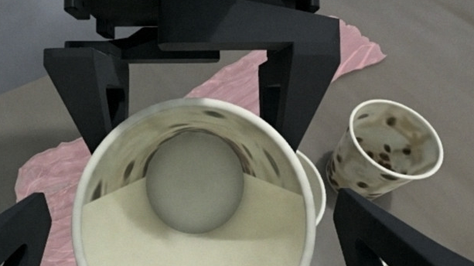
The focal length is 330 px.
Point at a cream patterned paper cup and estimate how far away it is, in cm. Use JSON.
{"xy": [233, 198], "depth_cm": 18.7}
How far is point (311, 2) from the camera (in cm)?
12.6
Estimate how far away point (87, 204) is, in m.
0.109
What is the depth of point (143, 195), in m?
0.180
